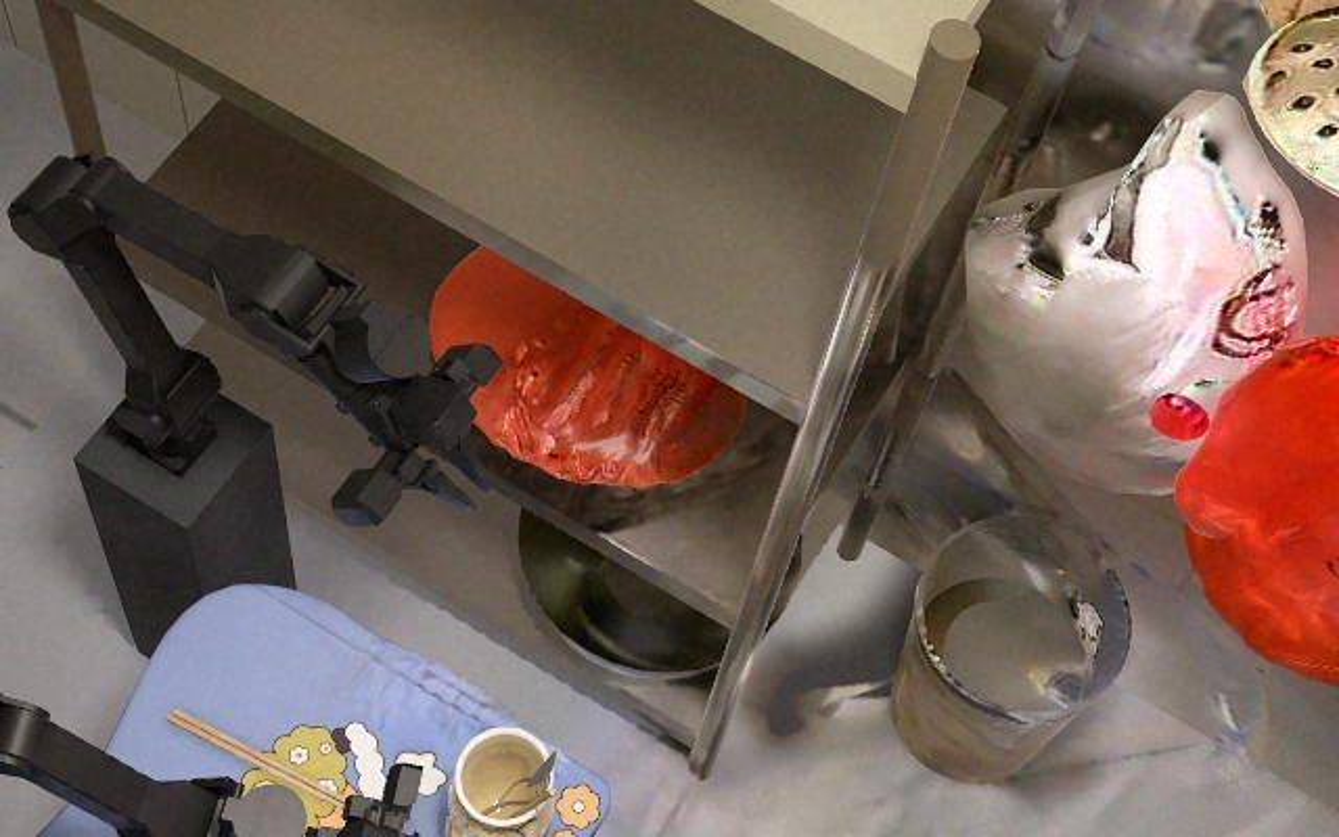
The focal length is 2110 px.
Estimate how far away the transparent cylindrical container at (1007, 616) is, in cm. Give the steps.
Physical size ≈ 23.5 cm
Edges: (927, 563), (1066, 725)
Size in pixels = √((1066 - 927)² + (725 - 563)²) = 213 px
Distance = focal length × physical size / size in pixels = 2110 × 23.5 / 213 = 232.8 cm
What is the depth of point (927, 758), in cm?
253.7
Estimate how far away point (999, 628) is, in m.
2.461
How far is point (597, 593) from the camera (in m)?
2.376
